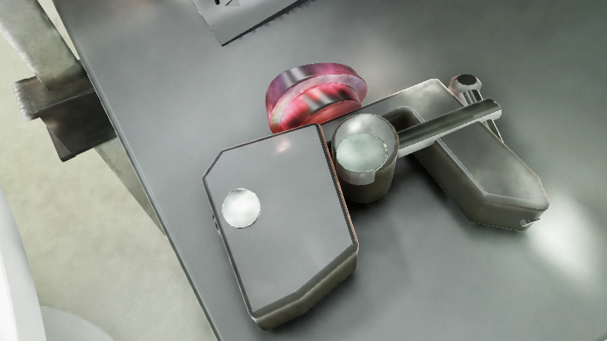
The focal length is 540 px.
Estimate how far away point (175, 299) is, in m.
0.963
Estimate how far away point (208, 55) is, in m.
0.185
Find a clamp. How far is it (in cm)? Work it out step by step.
Position in the image: (285, 195)
Endpoints: (215, 224), (501, 113)
Apparent span = √((501 - 215)² + (224 - 113)²) = 307 px
True span ≈ 8.1 cm
Depth = focal length × true span / apparent span = 540 × 8.1 / 307 = 14.2 cm
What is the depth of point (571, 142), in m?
0.161
